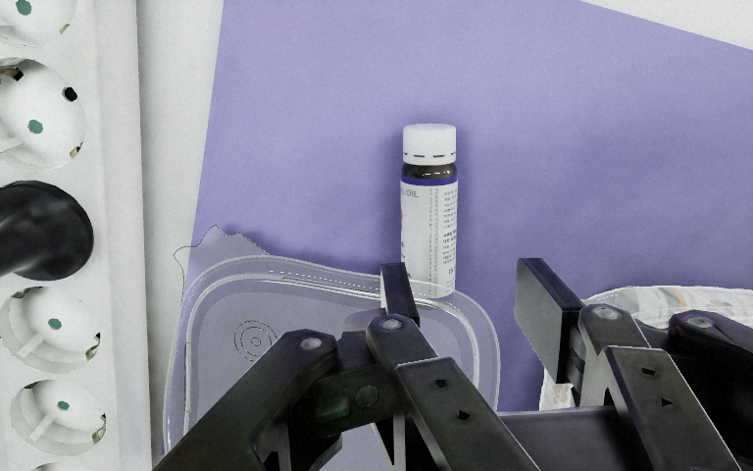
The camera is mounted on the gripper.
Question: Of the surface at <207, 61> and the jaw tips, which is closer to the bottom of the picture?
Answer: the jaw tips

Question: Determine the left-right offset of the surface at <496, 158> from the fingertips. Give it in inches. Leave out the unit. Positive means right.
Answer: 1.2

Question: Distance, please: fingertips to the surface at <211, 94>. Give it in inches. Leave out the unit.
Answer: 5.2

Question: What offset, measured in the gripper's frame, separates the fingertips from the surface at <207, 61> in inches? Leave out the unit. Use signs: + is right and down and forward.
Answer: (-3.6, -2.6, 3.2)

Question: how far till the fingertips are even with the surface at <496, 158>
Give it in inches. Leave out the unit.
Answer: 3.1

